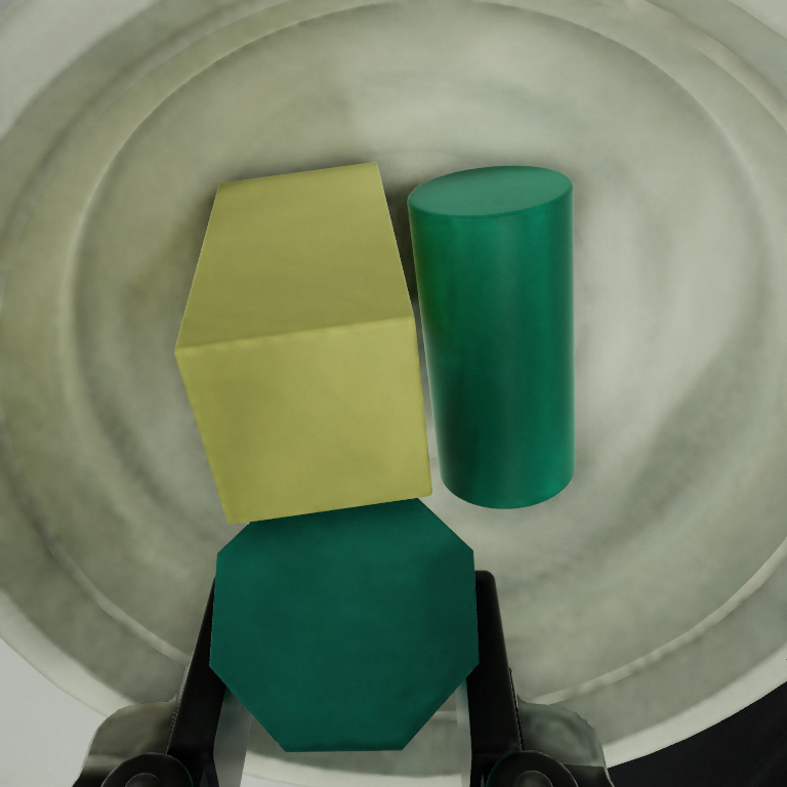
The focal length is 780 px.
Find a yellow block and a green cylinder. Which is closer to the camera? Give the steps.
Yellow block: at (276, 278), depth ~ 10.6 cm
Green cylinder: at (501, 387), depth ~ 13.7 cm
Depths: 10.6 < 13.7
Closer: yellow block
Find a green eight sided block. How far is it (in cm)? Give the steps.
Pixel: (287, 604)
Edges: (211, 634), (477, 621)
Apparent size = sqrt((477 - 211)**2 + (634 - 621)**2) = 266 px
Actual size ~ 3.7 cm
Distance from the camera = focal length * actual size / apparent size = 780 * 3.7 / 266 = 10.8 cm
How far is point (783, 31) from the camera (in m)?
0.08
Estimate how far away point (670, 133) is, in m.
0.13
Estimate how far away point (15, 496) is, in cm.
12.6
